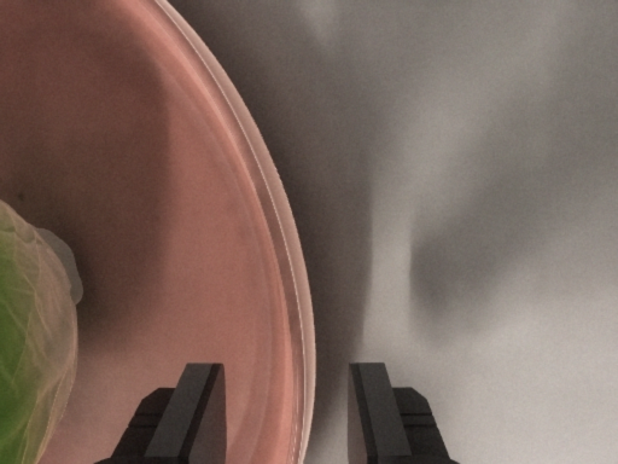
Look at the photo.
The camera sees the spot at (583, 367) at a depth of 15 cm.
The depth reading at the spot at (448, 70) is 15 cm.
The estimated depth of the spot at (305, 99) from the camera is 16 cm.
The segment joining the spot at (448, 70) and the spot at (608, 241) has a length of 5 cm.
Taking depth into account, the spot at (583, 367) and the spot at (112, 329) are 13 cm apart.
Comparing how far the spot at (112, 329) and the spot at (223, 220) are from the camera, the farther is the spot at (112, 329).
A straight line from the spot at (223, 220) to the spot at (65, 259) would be 6 cm long.
